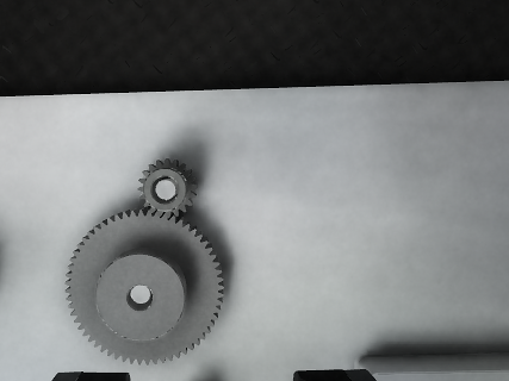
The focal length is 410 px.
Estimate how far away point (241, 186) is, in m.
0.165
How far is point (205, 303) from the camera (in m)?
0.161
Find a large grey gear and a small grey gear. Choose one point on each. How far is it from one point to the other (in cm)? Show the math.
Large grey gear: pixel (192, 287), depth ~ 16.0 cm
Small grey gear: pixel (169, 207), depth ~ 14.6 cm
Difference in the image plane ~ 3.2 cm
Depth difference = 16.0 - 14.6 = 1.4 cm
Straight-line distance = sqrt(difference in the image plane**2 + depth difference**2) = sqrt(3.2**2 + 1.4**2) = 3.5 cm
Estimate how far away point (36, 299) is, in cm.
17.2
